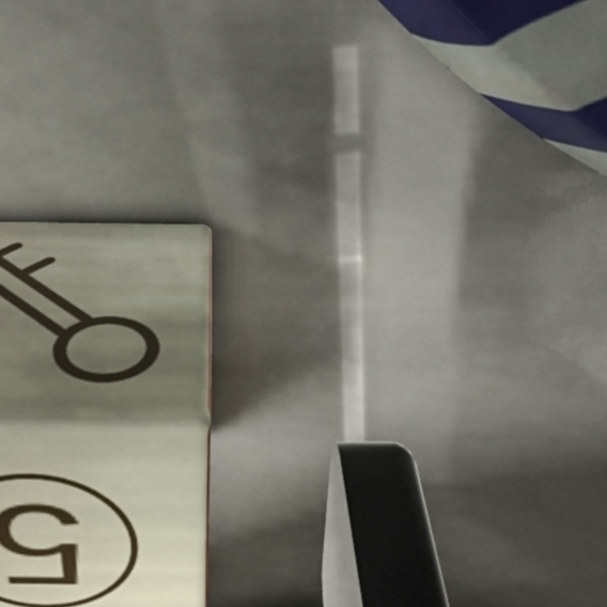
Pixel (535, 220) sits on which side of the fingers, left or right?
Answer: right
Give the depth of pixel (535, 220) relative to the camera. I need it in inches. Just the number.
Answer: 4.3
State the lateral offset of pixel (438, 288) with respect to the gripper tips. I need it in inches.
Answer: right 1.5
